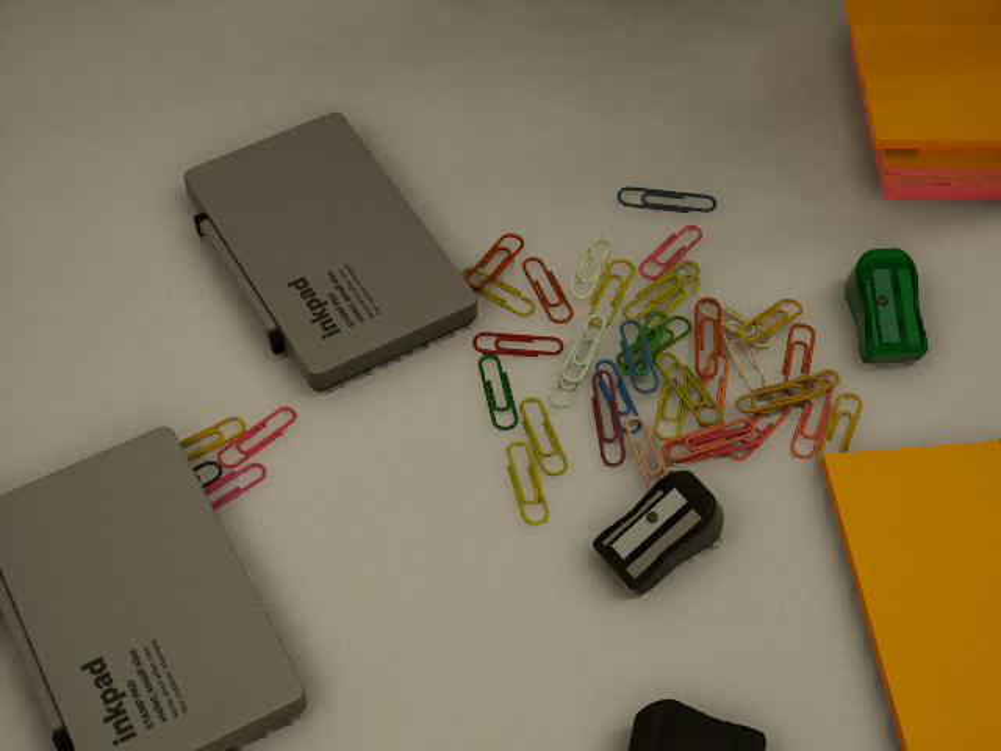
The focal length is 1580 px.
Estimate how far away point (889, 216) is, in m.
0.530
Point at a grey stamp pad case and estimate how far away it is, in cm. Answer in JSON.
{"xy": [324, 226], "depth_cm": 50.8}
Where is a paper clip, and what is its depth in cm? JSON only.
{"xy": [720, 441], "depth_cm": 47.0}
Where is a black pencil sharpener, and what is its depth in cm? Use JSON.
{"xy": [690, 518], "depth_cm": 43.9}
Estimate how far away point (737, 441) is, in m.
0.476
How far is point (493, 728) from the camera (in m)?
0.422
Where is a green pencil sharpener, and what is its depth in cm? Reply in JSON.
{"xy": [886, 279], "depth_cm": 49.2}
